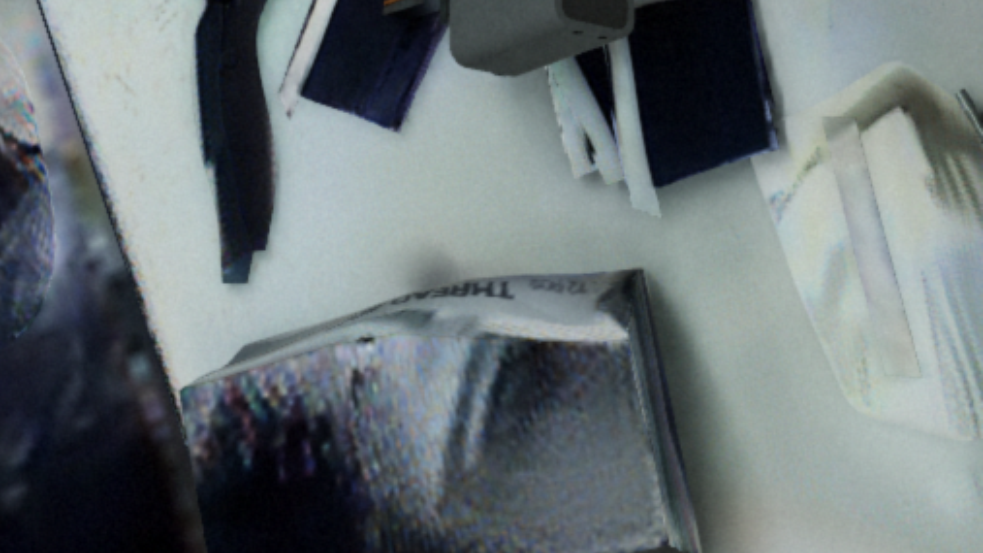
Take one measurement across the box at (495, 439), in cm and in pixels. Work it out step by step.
True size ≈ 21.8 cm
Endpoints: (197, 501), (670, 403)
Size in pixels = √((670 - 197)² + (501 - 403)²) = 483 px
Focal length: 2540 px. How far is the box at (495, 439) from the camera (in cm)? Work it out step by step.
Depth = focal length × true size / size in pixels = 2540 × 21.8 / 483 = 114.6 cm
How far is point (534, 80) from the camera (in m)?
1.291
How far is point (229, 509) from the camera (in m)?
1.126
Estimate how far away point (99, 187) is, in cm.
135.4
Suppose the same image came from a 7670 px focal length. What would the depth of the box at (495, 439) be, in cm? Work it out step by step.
Depth = focal length × true size / size in pixels = 7670 × 21.8 / 483 = 346.2 cm
